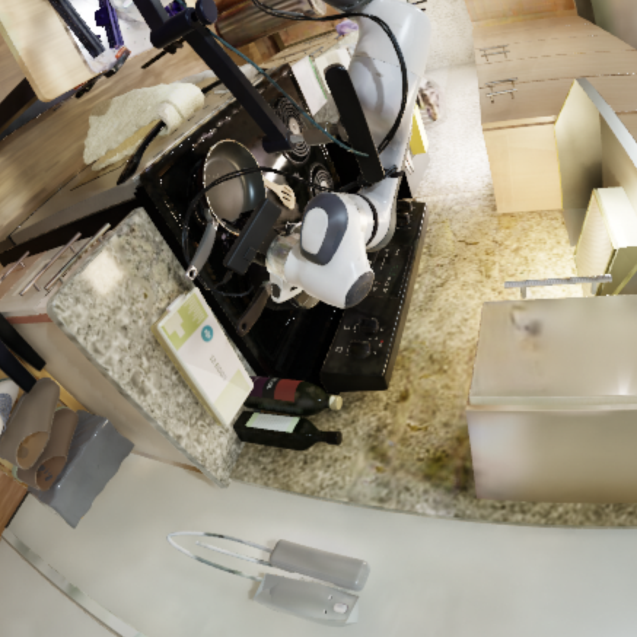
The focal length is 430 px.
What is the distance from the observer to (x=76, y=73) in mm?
696

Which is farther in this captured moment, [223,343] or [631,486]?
[223,343]

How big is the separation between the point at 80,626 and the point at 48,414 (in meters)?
0.580

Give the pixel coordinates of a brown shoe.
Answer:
(37, 407)

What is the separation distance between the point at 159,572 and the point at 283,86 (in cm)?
138.4

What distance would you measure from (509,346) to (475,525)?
0.398 meters

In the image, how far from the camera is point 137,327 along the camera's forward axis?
77.0 cm

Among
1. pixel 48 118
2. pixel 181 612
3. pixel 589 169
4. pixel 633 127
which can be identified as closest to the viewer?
pixel 181 612

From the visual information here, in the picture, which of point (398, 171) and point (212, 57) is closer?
point (212, 57)

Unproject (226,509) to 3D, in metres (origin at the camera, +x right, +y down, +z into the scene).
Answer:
(-0.218, 0.470, 0.972)

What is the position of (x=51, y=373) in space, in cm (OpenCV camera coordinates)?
(-68.8, 14.5, 96.4)

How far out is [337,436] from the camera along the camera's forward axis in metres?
0.912

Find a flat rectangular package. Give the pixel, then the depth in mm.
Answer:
(207,357), 851 mm

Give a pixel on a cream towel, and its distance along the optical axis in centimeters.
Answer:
(120, 129), 89.3 centimeters

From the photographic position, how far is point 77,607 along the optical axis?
84.0 cm

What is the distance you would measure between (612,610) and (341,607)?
0.503 m

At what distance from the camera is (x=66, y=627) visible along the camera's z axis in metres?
0.793

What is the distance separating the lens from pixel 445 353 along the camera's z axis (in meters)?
1.037

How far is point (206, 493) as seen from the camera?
102.8 centimetres

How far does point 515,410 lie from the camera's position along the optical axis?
539 millimetres
